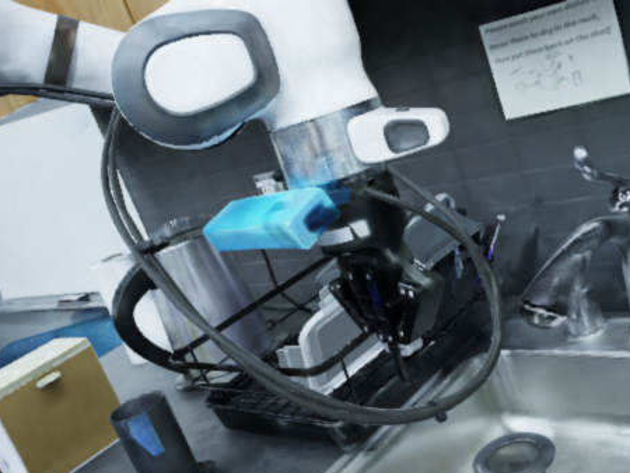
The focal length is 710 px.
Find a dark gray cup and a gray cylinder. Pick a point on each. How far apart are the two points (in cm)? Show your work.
Dark gray cup: pixel (143, 445), depth ≈ 77.8 cm
Gray cylinder: pixel (504, 465), depth ≈ 72.8 cm
Gap across the image ≈ 39.0 cm
Depth gap = 77.8 - 72.8 = 5.0 cm
Straight-line distance = √(gap across the image² + depth gap²) = √(39.0² + 5.0²) = 39.3 cm
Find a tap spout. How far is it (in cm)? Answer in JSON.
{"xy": [566, 284], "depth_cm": 58.4}
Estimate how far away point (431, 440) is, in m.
0.873
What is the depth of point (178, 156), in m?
1.428
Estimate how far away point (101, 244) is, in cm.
208.7
